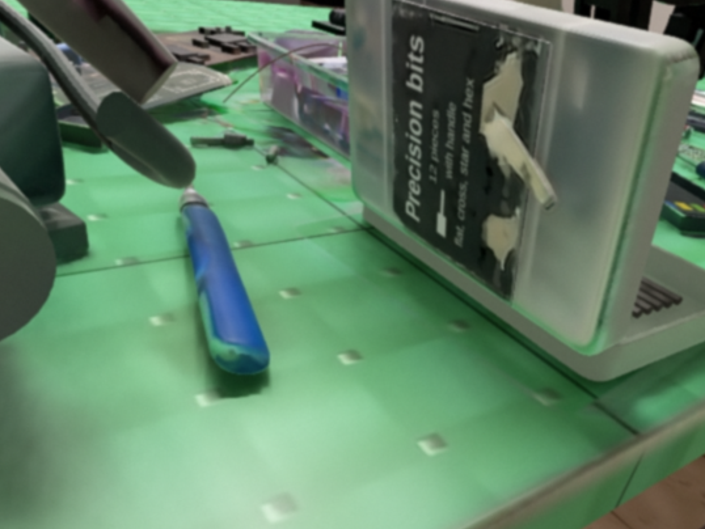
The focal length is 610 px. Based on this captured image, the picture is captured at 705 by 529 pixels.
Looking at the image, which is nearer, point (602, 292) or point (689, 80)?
point (689, 80)

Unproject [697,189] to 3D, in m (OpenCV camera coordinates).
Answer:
(0.191, -0.042, 0.341)

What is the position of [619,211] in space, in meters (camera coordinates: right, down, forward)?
(0.060, -0.012, 0.139)

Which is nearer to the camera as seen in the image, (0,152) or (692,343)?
(0,152)

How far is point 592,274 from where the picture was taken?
15.2 cm

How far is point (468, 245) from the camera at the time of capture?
19.1cm

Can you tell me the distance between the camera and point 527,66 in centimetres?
14.6

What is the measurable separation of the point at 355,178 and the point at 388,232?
0.025 m

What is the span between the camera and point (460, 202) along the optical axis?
186mm

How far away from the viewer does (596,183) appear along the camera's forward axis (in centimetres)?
14.2

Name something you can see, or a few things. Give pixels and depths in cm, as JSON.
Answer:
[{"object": "blue screwdriver", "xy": [243, 343], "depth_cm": 14.9}]

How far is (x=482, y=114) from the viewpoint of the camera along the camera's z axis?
0.165 meters

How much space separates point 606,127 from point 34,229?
0.389 ft

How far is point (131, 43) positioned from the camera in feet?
0.267

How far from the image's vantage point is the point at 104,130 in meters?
0.084

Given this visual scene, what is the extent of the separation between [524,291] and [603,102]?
0.061 m

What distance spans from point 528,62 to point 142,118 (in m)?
0.097

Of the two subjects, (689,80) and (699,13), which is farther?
(699,13)
